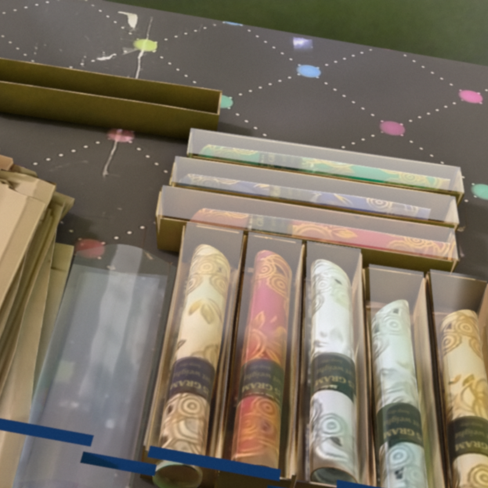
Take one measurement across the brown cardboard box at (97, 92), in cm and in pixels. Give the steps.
Real span ≈ 2.9 cm
Edge pixels: (92, 125), (100, 73)
Apparent span = √((100 - 92)² + (125 - 73)²) = 53 px
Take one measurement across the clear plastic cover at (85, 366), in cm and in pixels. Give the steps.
Real span ≈ 4.4 cm
Edge pixels: (43, 358), (153, 380)
Apparent span = √((153 - 43)² + (380 - 358)²) = 112 px
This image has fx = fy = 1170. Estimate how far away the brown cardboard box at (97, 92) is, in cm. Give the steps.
Depth = focal length · real span / apparent span = 1170 · 2.9 / 53 = 64.0 cm
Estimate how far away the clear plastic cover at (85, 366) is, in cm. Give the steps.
Depth = focal length · real span / apparent span = 1170 · 4.4 / 112 = 46.0 cm
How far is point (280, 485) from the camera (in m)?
0.42
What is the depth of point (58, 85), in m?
0.61
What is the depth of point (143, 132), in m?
0.60
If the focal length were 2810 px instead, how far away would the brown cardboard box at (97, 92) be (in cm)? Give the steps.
Depth = focal length · real span / apparent span = 2810 · 2.9 / 53 = 153.8 cm
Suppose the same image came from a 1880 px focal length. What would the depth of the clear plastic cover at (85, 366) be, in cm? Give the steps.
Depth = focal length · real span / apparent span = 1880 · 4.4 / 112 = 73.9 cm
